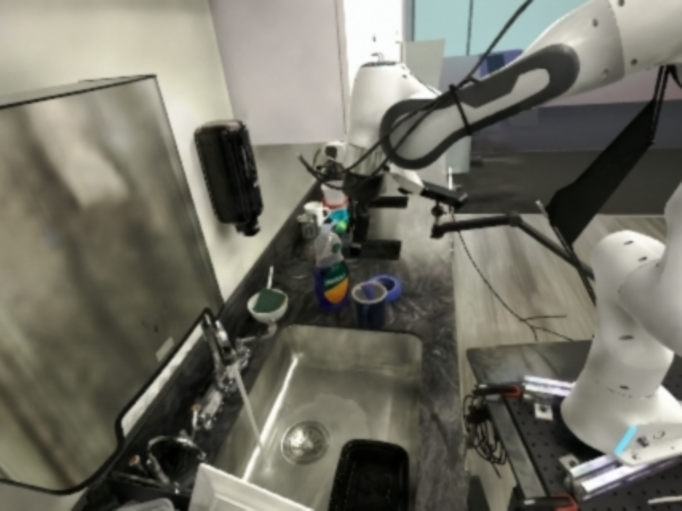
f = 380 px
(1) Please identify which of the surface at (665, 32) and the soap bottle at (334, 297) is nearest the camera.
Solution: surface at (665, 32)
(2) What's the distance to the white bowl at (277, 315) from the camera position? I need it in inches. Just the number.
Solution: 42.7
(3) Is it the surface at (563, 190) or the surface at (240, 47) that's closer to the camera?
Solution: surface at (563, 190)
(4) Compare the depth of the surface at (224, 99) and the surface at (277, 261). Which is farther?
Solution: surface at (277, 261)
(5) The dark blue cup at (366, 293) and the surface at (494, 411): which one is nearer to the camera?
Solution: surface at (494, 411)
